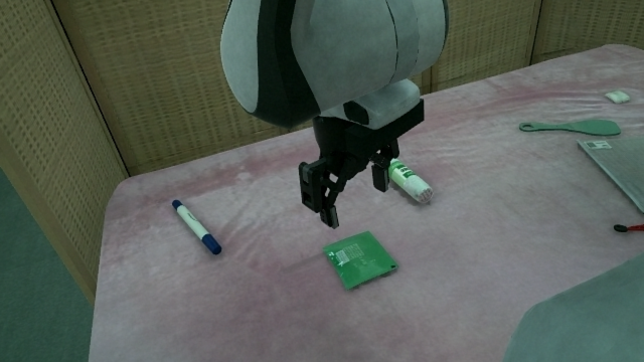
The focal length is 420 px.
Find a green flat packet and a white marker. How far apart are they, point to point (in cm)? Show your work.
Green flat packet: at (356, 262), depth ≈ 63.2 cm
White marker: at (182, 213), depth ≈ 76.1 cm
Difference across the image ≈ 30.8 cm
Depth difference = 76.1 - 63.2 = 12.9 cm
Total distance = √(difference across the image² + depth difference²) = √(30.8² + 12.9²) = 33.4 cm
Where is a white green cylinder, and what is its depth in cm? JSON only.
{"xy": [398, 176], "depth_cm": 76.3}
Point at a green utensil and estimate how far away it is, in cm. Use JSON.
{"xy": [590, 127], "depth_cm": 86.9}
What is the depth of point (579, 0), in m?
1.42
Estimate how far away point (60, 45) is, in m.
0.96
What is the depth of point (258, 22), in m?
0.25
